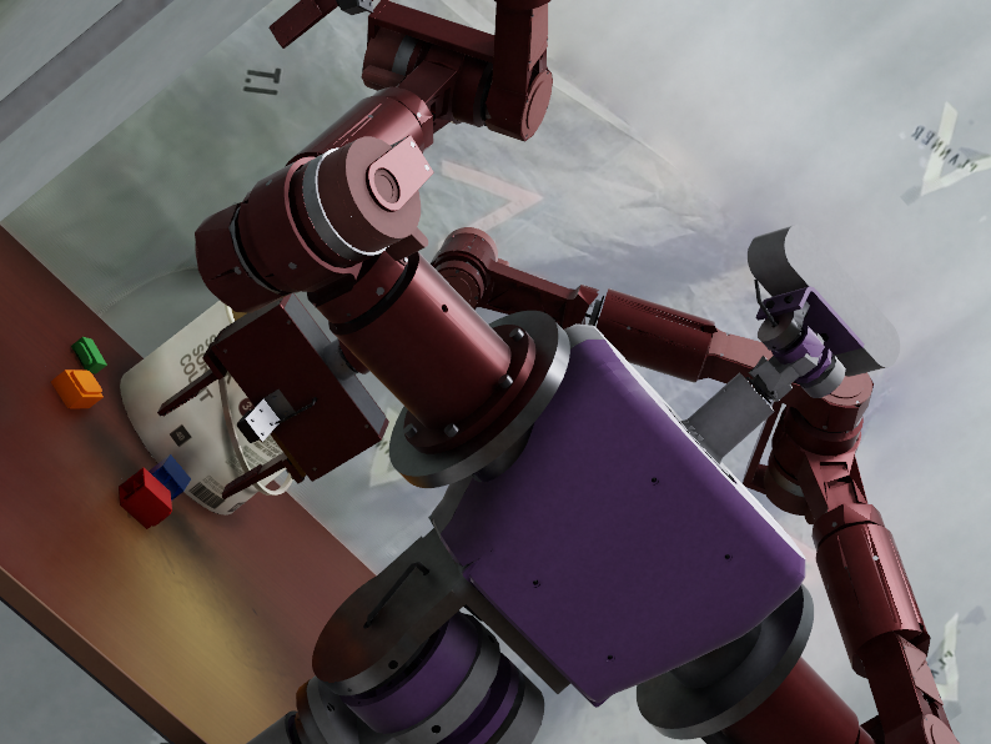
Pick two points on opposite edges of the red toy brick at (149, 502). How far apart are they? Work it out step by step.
True span ~ 5.1 cm
Endpoints: (127, 480), (164, 517)
Span in the image = sqrt((164 - 127)**2 + (517 - 480)**2) = 52 px
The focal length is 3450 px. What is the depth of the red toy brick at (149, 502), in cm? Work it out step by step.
Distance = focal length * true span / span in the image = 3450 * 5.1 / 52 = 338.4 cm
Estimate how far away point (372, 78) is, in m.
2.992
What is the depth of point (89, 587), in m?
3.001
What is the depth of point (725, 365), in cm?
314.7
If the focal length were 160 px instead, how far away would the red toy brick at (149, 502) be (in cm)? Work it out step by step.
Distance = focal length * true span / span in the image = 160 * 5.1 / 52 = 15.7 cm
